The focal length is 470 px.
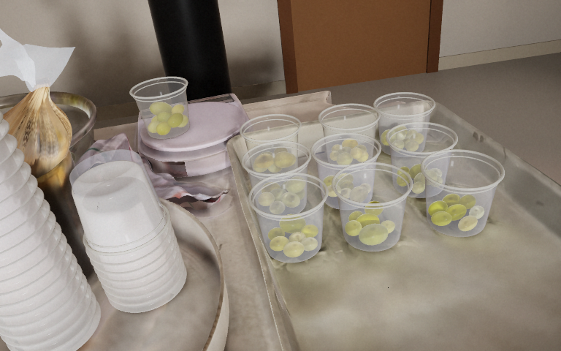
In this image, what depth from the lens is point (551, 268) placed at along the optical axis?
415mm

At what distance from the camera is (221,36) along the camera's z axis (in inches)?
43.99

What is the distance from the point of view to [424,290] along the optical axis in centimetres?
40.8

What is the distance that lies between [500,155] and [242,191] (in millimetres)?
289

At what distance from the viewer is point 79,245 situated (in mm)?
444

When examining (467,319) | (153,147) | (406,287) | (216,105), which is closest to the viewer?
(467,319)

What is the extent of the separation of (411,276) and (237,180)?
0.209 meters

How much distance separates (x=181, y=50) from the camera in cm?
107.0

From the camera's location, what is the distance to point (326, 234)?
48.7cm

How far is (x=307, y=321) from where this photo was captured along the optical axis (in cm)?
39.2

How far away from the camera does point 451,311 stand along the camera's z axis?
38.5cm

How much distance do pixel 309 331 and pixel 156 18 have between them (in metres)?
0.877

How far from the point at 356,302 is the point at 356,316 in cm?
1.6

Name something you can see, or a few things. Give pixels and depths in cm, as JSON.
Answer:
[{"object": "clear plastic cup", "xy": [168, 112], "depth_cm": 60.1}]

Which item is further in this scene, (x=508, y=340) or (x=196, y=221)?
(x=196, y=221)

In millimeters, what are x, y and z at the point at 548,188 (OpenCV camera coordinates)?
(262, 12, 461)

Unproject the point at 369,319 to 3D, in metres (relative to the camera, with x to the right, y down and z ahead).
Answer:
(0.073, 0.118, 0.387)

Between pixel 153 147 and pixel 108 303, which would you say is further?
pixel 153 147
